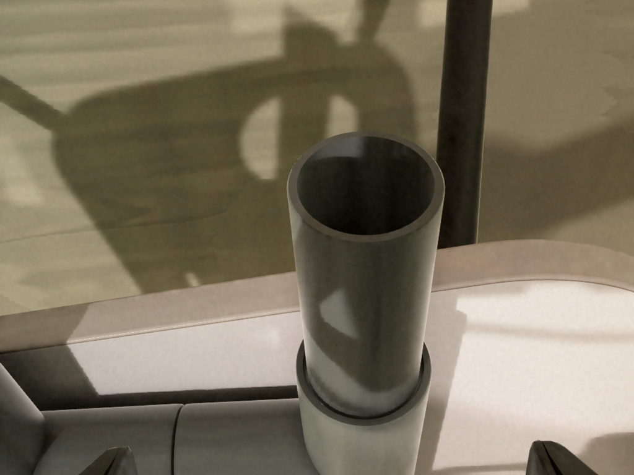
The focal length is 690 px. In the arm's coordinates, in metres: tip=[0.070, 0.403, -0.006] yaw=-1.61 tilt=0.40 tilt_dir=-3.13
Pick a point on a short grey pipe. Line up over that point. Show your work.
Short grey pipe: at (358, 347)
Going straight down, the gripper lands at: (317, 276)
Gap right in the picture ≈ 0.007 m
Gap up in the picture ≈ -0.019 m
Picture right, in the arm's axes = (cos(yaw), sin(yaw)) = (cos(-1.61), sin(-1.61)) = (-0.039, -0.999)
Picture up, in the arm's axes = (-sin(yaw), cos(yaw)) = (0.999, -0.039)
Move = gap right * picture right + gap up * picture up = 0.007 * (-0.039, -0.999) + (-0.019) * (0.999, -0.039) = (-0.019, -0.006) m
Target = tip + move = (0.070, 0.403) + (-0.019, -0.006) = (0.051, 0.397) m
Distance to move = sqrt((-0.019)^2 + (-0.006)^2) = 0.01992 m
Lined up already (within 0.02 m)? 0.01992 < 0.02, so yes
